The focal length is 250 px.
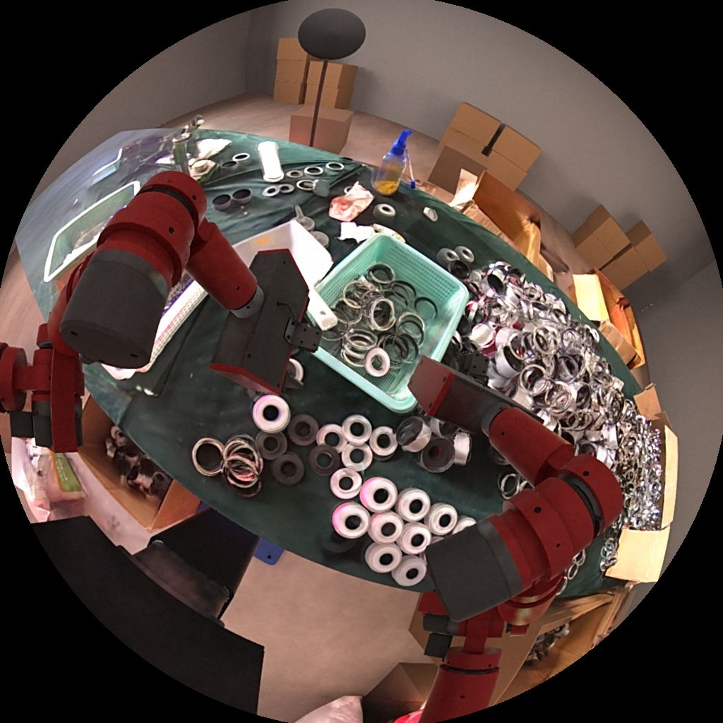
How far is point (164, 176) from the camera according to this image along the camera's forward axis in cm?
9.5

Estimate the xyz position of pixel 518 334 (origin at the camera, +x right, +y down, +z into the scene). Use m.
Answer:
(0.362, -0.063, 0.507)

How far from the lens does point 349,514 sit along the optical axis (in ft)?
1.294

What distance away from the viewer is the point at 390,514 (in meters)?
0.413

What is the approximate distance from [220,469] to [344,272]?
0.455 meters

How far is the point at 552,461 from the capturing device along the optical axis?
13.0 centimetres

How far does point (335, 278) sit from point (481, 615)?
605mm

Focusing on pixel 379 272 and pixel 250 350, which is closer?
pixel 250 350

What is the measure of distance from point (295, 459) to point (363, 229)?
0.630 metres

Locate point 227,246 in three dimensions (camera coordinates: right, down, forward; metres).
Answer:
(-0.106, -0.091, 0.168)

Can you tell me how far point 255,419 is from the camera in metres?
0.416

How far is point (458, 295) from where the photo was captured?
1.888ft

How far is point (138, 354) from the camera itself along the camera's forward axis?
0.088 m

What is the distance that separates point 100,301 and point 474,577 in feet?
0.696

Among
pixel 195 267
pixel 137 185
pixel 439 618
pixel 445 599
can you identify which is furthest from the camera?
pixel 137 185

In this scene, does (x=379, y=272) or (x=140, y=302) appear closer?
(x=140, y=302)

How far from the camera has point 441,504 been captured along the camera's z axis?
445mm
